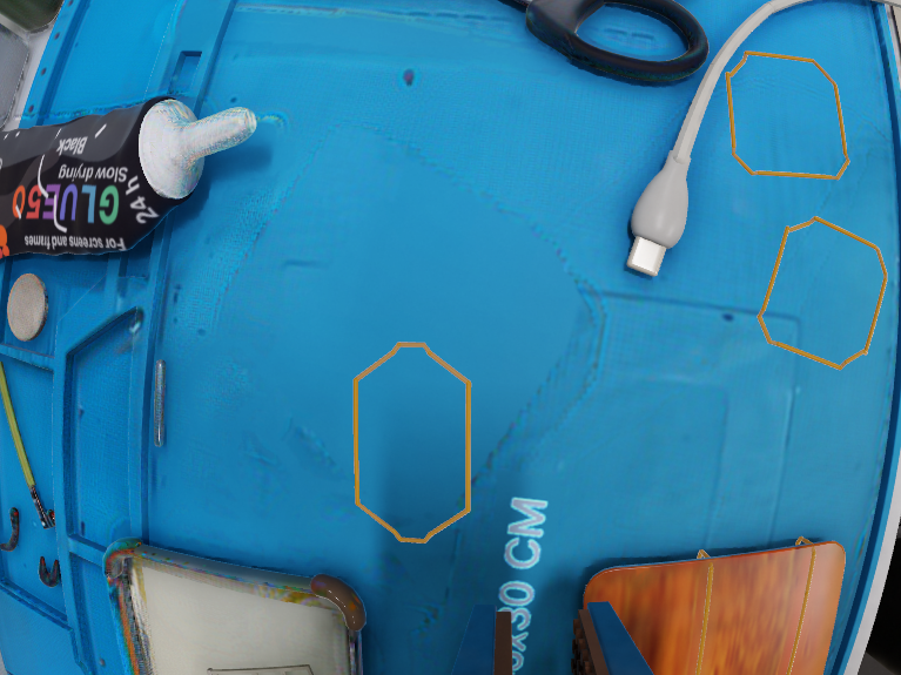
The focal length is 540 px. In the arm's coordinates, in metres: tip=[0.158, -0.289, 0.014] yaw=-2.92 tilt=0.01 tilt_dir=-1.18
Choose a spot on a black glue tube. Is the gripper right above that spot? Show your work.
Black glue tube: at (78, 206)
Where the gripper would land: (533, 583)
Error right in the picture ≈ -0.130 m
Error up in the picture ≈ 0.101 m
Picture right, in the arm's axes = (cos(yaw), sin(yaw)) = (cos(-2.92), sin(-2.92)) = (-0.976, -0.220)
Picture up, in the arm's axes = (-sin(yaw), cos(yaw)) = (0.220, -0.976)
Move = error right × picture right + error up × picture up = -0.130 × (-0.976, -0.220) + 0.101 × (0.220, -0.976) = (0.149, -0.070) m
Target = tip + move = (0.158, -0.289) + (0.149, -0.070) = (0.307, -0.359) m
Distance to move = √(0.149² + (-0.070)²) = 0.165 m
Lined up (within 0.02 m)? 0.165 ≥ 0.02, so no
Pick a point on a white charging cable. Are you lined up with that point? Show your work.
White charging cable: at (720, 58)
Where the gripper would land: (533, 583)
Error right in the picture ≈ 0.053 m
Error up in the picture ≈ 0.143 m
Picture right, in the arm's axes = (cos(yaw), sin(yaw)) = (cos(-2.92), sin(-2.92)) = (-0.976, -0.220)
Picture up, in the arm's axes = (-sin(yaw), cos(yaw)) = (0.220, -0.976)
Move = error right × picture right + error up × picture up = 0.053 × (-0.976, -0.220) + 0.143 × (0.220, -0.976) = (-0.020, -0.151) m
Target = tip + move = (0.158, -0.289) + (-0.020, -0.151) = (0.138, -0.440) m
Distance to move = √((-0.020)² + (-0.151)²) = 0.152 m
Lined up (within 0.02 m)? 0.152 ≥ 0.02, so no
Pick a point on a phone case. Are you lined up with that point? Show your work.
Phone case: at (263, 621)
Where the gripper would land: (533, 583)
Error right in the picture ≈ -0.076 m
Error up in the picture ≈ -0.017 m
Picture right, in the arm's axes = (cos(yaw), sin(yaw)) = (cos(-2.92), sin(-2.92)) = (-0.976, -0.220)
Picture up, in the arm's axes = (-sin(yaw), cos(yaw)) = (0.220, -0.976)
Move = error right × picture right + error up × picture up = -0.076 × (-0.976, -0.220) + (-0.017) × (0.220, -0.976) = (0.070, 0.033) m
Target = tip + move = (0.158, -0.289) + (0.070, 0.033) = (0.228, -0.256) m
Distance to move = √(0.070² + 0.033²) = 0.077 m
Lined up (within 0.02 m)? 0.077 ≥ 0.02, so no
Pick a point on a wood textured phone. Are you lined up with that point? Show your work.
Wood textured phone: at (647, 596)
Where the gripper would land: (533, 583)
Error right in the picture ≈ 0.028 m
Error up in the picture ≈ 0.000 m
Picture right, in the arm's axes = (cos(yaw), sin(yaw)) = (cos(-2.92), sin(-2.92)) = (-0.976, -0.220)
Picture up, in the arm's axes = (-sin(yaw), cos(yaw)) = (0.220, -0.976)
Move = error right × picture right + error up × picture up = 0.028 × (-0.976, -0.220) + 0.000 × (0.220, -0.976) = (-0.027, -0.006) m
Target = tip + move = (0.158, -0.289) + (-0.027, -0.006) = (0.131, -0.295) m
Distance to move = √((-0.027)² + (-0.006)²) = 0.028 m
Lined up (within 0.02 m)? 0.028 ≥ 0.02, so no
